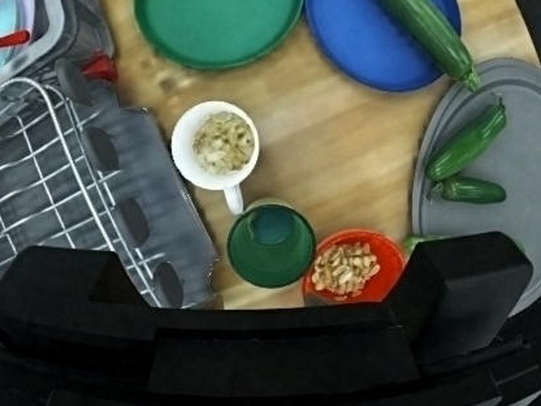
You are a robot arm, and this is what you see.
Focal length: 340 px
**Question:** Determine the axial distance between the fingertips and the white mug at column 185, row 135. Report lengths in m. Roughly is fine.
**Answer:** ~0.18 meters

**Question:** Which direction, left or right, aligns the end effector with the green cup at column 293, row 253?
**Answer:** right

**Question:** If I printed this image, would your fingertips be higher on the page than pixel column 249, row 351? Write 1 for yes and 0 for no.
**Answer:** 1

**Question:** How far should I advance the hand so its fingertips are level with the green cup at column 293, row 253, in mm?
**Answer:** ~140 millimeters

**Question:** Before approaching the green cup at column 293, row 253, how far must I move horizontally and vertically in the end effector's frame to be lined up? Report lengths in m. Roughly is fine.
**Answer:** 0.03 meters to the right and 0.10 meters down

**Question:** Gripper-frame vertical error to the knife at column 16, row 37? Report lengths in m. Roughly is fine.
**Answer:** 0.12 meters up

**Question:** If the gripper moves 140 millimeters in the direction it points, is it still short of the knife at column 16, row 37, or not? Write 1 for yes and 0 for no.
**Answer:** 1

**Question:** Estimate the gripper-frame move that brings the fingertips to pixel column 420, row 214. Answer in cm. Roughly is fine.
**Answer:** 19 centimeters to the right, 8 centimeters down and 18 centimeters forward

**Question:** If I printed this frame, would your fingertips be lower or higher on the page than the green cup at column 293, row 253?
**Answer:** lower

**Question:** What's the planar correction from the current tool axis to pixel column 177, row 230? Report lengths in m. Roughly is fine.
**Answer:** 0.08 meters to the left and 0.09 meters down

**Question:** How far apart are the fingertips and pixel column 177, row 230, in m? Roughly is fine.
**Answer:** ~0.21 meters

